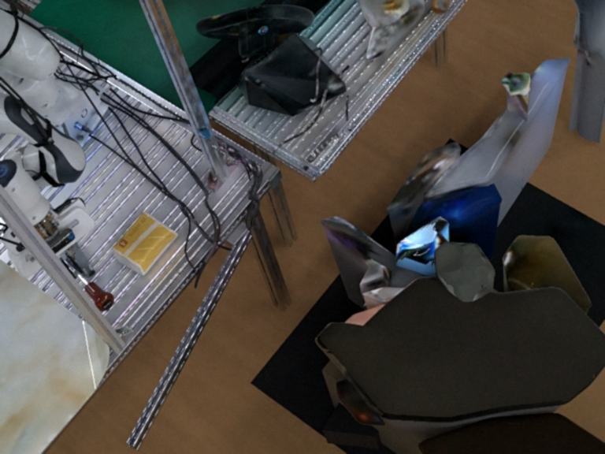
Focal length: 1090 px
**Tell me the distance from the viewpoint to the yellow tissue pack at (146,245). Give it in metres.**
2.50 metres from the camera.

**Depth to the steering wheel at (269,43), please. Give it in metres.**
Approximately 2.66 metres.

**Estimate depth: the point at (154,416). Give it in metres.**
Roughly 2.45 metres.

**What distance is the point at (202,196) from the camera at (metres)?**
Estimated at 2.61 metres.

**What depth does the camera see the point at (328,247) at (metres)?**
Around 3.34 metres.

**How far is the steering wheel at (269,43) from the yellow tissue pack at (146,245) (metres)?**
About 0.58 metres.

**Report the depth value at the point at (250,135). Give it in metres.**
2.73 metres, roughly.

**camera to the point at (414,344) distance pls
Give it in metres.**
Close to 2.58 metres.

